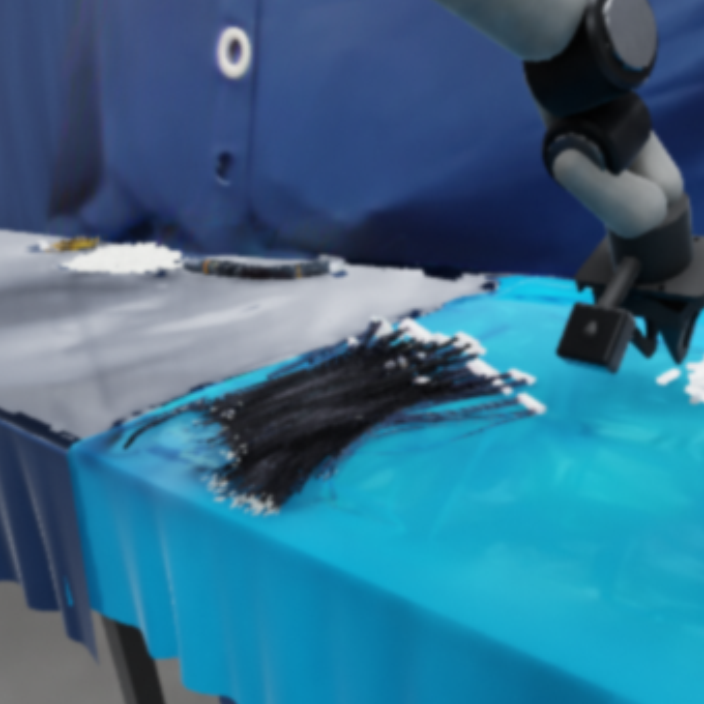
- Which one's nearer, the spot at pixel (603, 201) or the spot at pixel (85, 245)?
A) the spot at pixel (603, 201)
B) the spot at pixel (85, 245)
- A
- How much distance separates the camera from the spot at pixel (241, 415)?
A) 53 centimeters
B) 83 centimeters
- A
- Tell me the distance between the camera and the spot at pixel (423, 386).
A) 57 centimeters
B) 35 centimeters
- A
